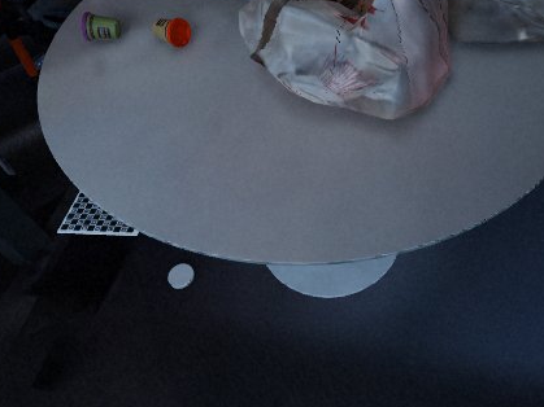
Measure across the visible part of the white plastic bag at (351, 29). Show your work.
Real span ~ 33.3 cm
Edges: (239, 26), (447, 33)
Span in the image = sqrt((447 - 239)**2 + (33 - 26)**2) = 208 px
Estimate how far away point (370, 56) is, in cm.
65.5
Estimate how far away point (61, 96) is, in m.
0.785
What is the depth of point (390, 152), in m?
0.689
